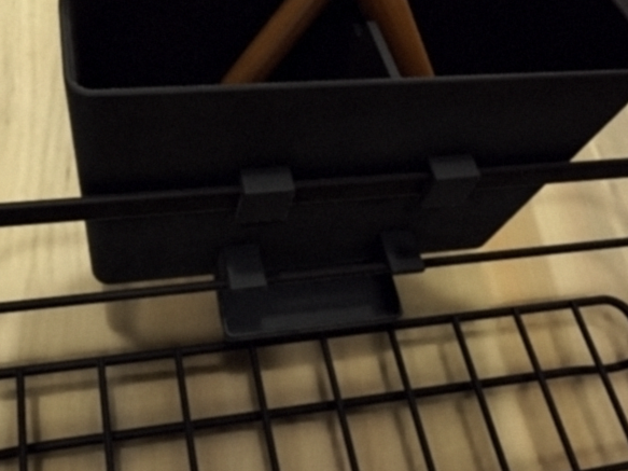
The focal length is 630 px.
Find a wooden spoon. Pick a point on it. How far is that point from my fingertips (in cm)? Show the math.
Where the fingertips would meet: at (260, 305), depth: about 7.3 cm
Wooden spoon: at (260, 56), depth: about 17.2 cm
Ahead = object depth - fingertip depth = 17.2 - 7.3 = 9.9 cm
Right of the fingertips: about 0.6 cm
Down from the fingertips: about -5.7 cm
Total distance = sqrt(ahead^2 + right^2 + down^2) = sqrt(9.9^2 + 0.6^2 + (-5.7)^2) = 11.4 cm
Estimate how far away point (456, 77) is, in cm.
15.0
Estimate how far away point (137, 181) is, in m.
0.162
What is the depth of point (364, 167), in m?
0.175
